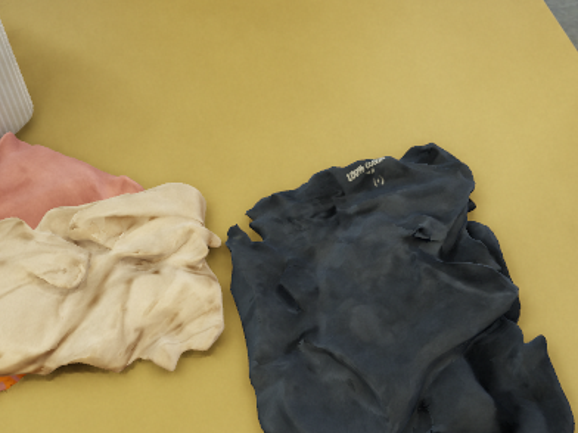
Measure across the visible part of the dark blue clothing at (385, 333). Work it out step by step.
Actual size ~ 20.7 cm
Opposite edges: (249, 368), (520, 300)
Size in the image = sqrt((520 - 249)**2 + (368 - 300)**2) = 279 px
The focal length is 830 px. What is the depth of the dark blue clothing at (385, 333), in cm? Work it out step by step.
Depth = focal length * actual size / size in the image = 830 * 20.7 / 279 = 61.6 cm
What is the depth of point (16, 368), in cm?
59.9
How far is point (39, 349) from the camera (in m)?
0.598
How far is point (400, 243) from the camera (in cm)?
65.3
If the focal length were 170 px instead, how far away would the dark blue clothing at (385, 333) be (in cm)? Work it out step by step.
Depth = focal length * actual size / size in the image = 170 * 20.7 / 279 = 12.6 cm
